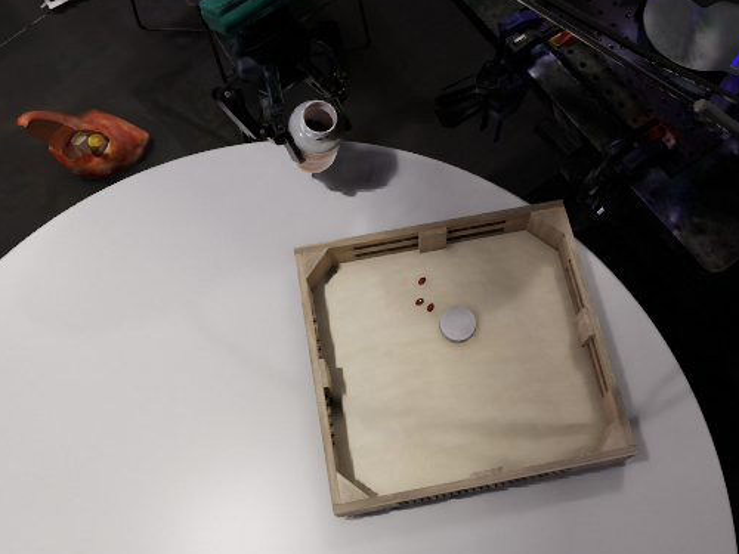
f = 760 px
Any idea how far the orange bag at pixel [132, 142] is from the wooden tray at pixel [367, 325]? No need to be exact.
57 in
Any idea how far the white bottle at pixel [318, 124] is from the white cap at pixel [463, 324]? No need to be exact.
10 in
Any idea how far point [439, 541] is from point [736, 498]? No need to be exact.
51 in
Any idea how far point [562, 272] is from point [387, 412]? No need to be exact.
10 in
Any idea how far point [158, 375] is from point [661, 483]? No need to be exact.
21 in
